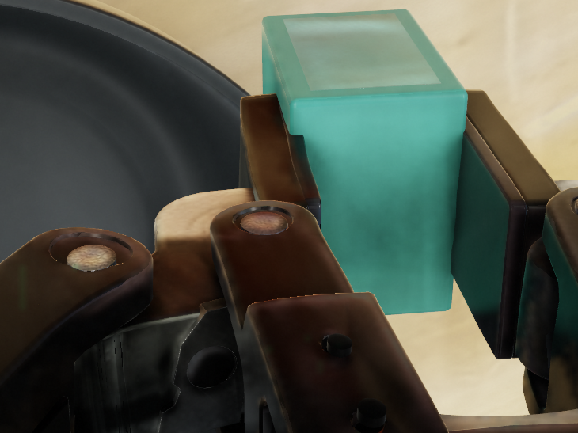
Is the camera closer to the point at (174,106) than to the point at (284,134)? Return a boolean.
False
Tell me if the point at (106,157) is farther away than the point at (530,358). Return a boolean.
True
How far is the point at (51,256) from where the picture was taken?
4.3 inches
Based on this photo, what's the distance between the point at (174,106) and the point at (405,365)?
7.4 inches
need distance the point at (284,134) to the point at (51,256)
1.8 inches
